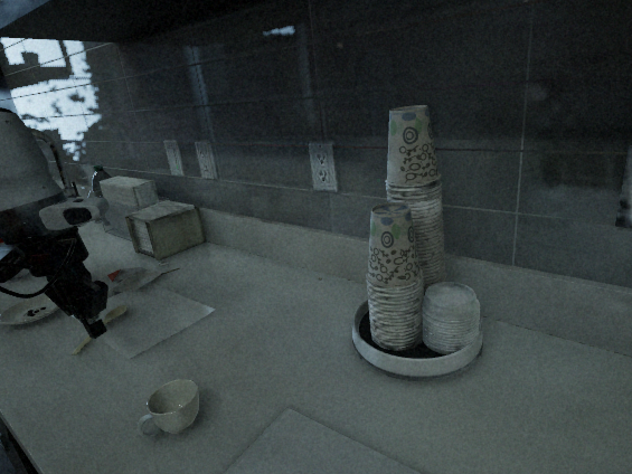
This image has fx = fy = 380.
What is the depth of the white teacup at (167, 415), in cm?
51.5
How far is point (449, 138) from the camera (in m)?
0.651
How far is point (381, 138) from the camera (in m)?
0.728
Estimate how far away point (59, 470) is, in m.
0.468
